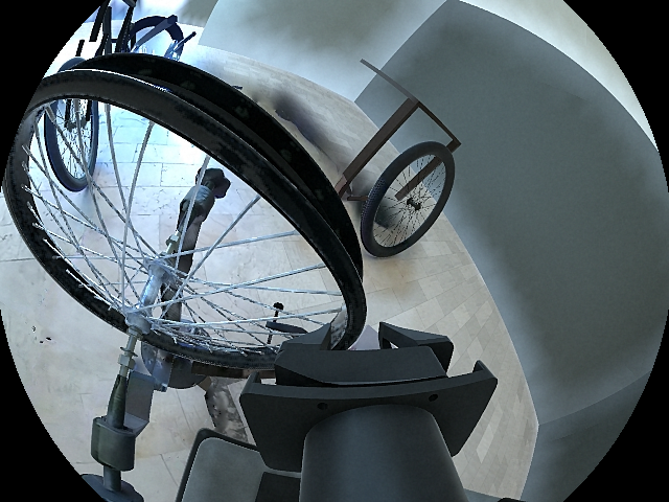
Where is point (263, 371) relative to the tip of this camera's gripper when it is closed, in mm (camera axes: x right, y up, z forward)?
(-141, -153, 191)

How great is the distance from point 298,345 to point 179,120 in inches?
3.95

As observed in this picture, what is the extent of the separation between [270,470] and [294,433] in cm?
48.2

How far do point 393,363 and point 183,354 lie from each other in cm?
38.3

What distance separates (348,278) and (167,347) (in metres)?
0.38

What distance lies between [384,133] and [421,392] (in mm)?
1387

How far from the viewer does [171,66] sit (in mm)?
63

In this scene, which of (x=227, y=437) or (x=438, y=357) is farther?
(x=227, y=437)

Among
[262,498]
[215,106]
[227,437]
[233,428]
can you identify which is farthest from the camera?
[233,428]

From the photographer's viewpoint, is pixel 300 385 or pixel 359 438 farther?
pixel 300 385

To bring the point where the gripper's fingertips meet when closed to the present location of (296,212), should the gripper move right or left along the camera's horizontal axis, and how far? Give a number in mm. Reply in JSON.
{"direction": "left", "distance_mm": 31}

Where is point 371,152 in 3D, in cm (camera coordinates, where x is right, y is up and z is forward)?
(22.2, 59.2, 130.4)

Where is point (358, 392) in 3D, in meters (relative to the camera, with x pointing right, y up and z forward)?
(0.008, -0.049, 0.070)

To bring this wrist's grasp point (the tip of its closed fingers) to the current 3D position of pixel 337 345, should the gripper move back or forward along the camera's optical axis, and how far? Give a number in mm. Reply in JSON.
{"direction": "forward", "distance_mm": 41}

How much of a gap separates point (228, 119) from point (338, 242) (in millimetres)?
76

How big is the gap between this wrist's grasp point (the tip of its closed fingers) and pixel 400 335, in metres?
0.06

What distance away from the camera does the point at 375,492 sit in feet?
0.12

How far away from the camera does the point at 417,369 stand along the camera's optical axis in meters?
0.08

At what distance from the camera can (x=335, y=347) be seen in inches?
8.67

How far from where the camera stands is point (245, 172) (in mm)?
74

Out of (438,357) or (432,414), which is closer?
(432,414)

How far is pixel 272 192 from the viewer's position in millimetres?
82

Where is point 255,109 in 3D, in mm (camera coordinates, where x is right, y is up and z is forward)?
(-35, 63, 86)

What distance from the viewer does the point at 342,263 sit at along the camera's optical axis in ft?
0.37

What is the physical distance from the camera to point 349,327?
0.18 m

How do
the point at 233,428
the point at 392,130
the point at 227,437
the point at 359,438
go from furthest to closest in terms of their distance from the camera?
1. the point at 392,130
2. the point at 233,428
3. the point at 227,437
4. the point at 359,438

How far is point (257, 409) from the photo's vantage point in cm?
6.9
